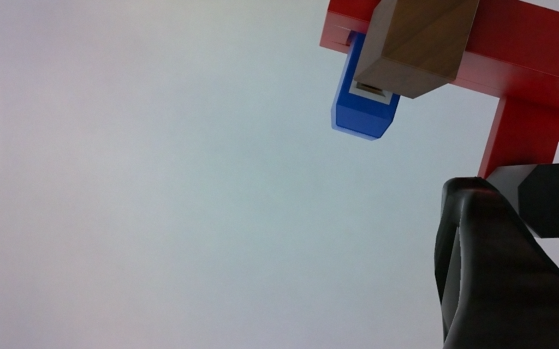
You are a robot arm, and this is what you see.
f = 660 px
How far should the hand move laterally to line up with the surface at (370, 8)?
Left 33 millimetres
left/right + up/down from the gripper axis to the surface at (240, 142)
Left 70 millimetres / down 123 millimetres
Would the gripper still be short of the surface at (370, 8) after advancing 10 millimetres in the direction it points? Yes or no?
Yes
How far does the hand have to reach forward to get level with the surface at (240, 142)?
288 millimetres
